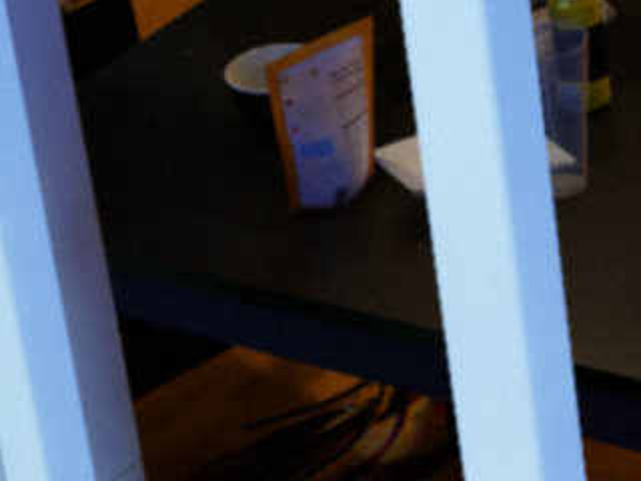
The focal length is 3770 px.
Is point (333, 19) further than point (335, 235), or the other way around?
point (333, 19)

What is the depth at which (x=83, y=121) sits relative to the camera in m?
4.23

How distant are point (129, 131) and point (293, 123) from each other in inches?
13.46

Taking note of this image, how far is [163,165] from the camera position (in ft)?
13.50

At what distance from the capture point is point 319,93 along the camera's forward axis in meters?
3.91

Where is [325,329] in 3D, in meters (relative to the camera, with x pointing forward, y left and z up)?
(3.869, -0.005, -0.091)

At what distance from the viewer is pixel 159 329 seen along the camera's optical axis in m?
4.93

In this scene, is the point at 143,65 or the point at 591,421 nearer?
the point at 591,421

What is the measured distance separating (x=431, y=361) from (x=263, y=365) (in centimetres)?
139.7

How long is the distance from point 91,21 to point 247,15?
385mm

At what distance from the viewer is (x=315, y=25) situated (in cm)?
437.7

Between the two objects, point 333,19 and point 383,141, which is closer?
point 383,141

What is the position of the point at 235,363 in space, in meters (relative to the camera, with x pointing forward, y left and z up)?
(5.194, 0.117, -0.169)

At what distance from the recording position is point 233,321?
394.8 centimetres

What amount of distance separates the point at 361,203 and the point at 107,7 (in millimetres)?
884

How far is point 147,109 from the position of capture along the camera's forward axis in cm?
424.0

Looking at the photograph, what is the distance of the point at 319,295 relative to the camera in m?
3.82
